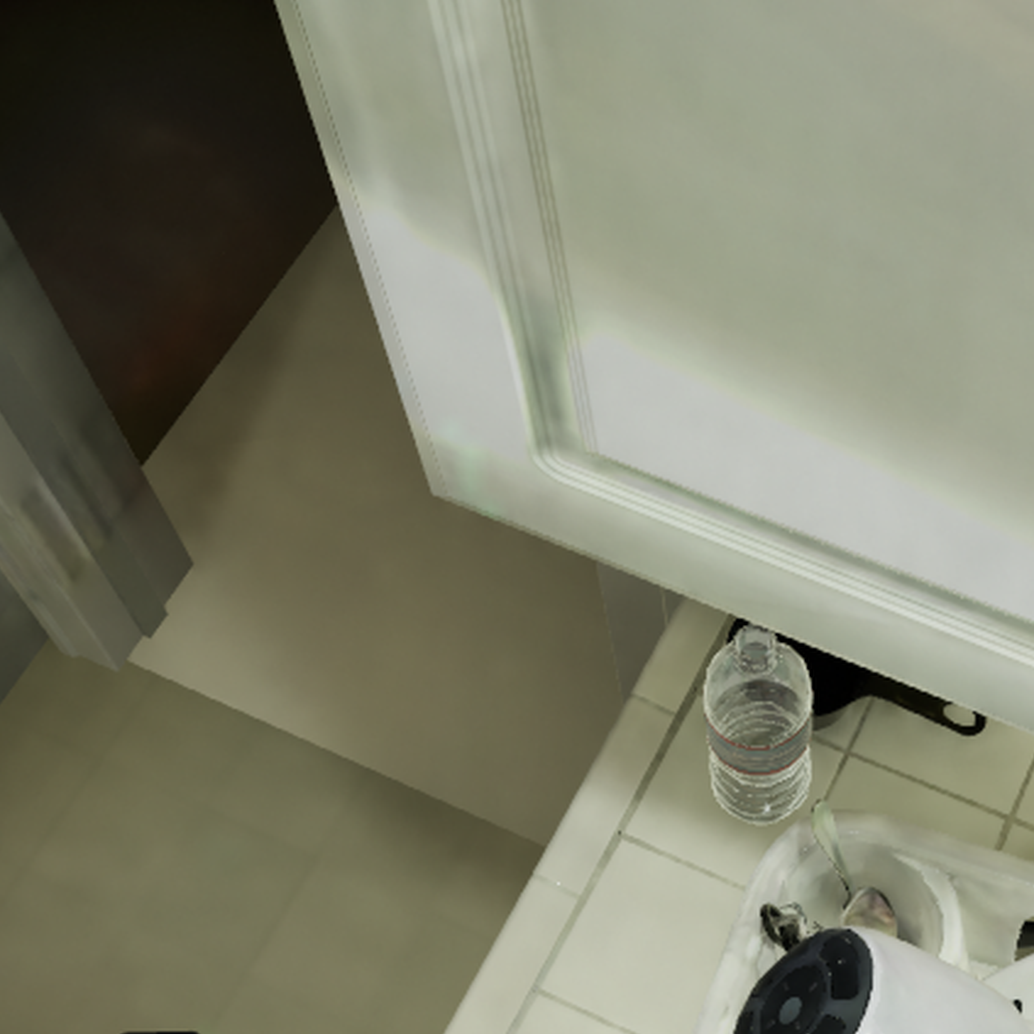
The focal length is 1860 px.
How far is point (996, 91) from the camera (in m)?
0.427
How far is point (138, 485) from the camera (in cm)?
218.1
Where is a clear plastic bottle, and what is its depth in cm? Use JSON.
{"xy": [744, 768], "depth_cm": 108.2}
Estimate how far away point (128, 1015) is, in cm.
206.9
